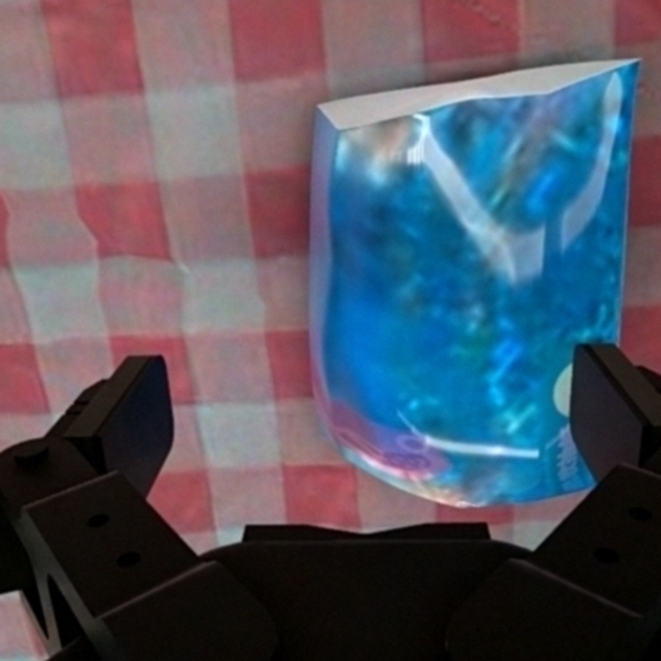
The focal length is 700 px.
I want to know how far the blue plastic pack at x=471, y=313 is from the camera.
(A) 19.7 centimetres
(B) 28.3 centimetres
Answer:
A
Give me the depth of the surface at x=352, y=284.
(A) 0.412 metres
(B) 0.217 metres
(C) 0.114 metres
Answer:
B
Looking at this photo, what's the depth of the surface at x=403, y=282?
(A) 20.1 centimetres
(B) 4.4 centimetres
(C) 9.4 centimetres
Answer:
A
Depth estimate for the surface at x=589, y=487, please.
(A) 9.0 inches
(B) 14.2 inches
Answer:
A
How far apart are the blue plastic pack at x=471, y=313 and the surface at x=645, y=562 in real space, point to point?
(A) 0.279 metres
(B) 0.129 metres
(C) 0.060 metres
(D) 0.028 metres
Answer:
B
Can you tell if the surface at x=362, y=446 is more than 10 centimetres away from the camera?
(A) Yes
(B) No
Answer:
A
